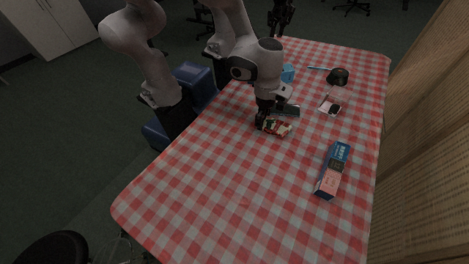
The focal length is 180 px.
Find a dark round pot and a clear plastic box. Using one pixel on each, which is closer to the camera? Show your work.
Dark round pot: pixel (341, 80), depth ~ 87.8 cm
Clear plastic box: pixel (334, 105), depth ~ 74.4 cm
Comparison: 74.4 < 87.8
Answer: clear plastic box
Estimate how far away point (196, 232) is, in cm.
53.7
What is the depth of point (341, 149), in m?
0.628
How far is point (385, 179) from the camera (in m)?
1.063
